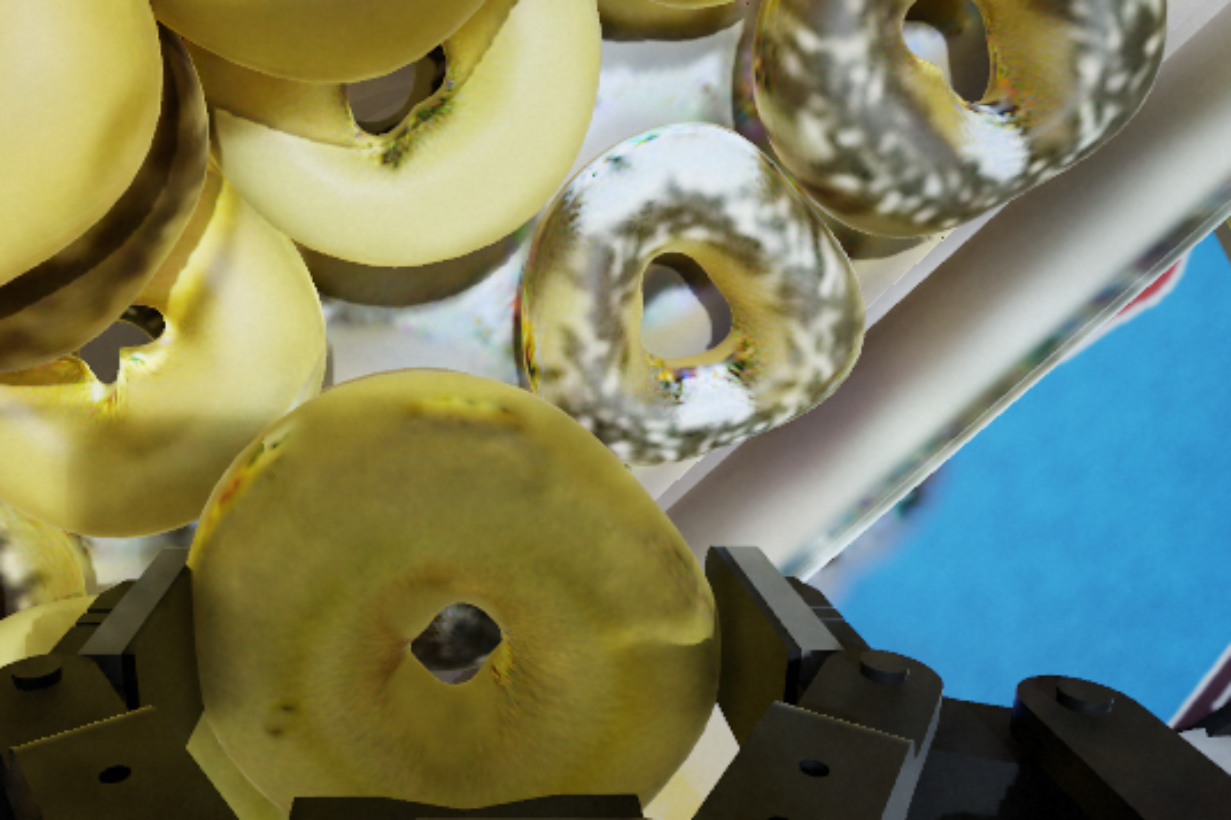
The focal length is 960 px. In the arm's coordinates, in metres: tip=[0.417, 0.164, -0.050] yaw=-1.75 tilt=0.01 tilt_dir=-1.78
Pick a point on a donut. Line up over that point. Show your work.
Donut: pixel (710, 391)
Spot straight below the gripper: (457, 497)
Gap right in the picture ~ 0.052 m
Gap up in the picture ~ 0.023 m
Picture right, in the arm's axes = (cos(yaw), sin(yaw)) = (cos(-1.75), sin(-1.75)) = (-0.178, -0.984)
Picture up, in the arm's axes = (-sin(yaw), cos(yaw)) = (0.984, -0.178)
Move = gap right * picture right + gap up * picture up = 0.052 * (-0.178, -0.984) + 0.023 * (0.984, -0.178) = (0.013, -0.055) m
New position = tip + move = (0.417, 0.164) + (0.013, -0.055) = (0.430, 0.109) m
Distance to move = sqrt(0.013**2 + (-0.055)**2) = 0.057 m
Lined up before the move (within 0.02 m)? 0.057 >= 0.02, so no
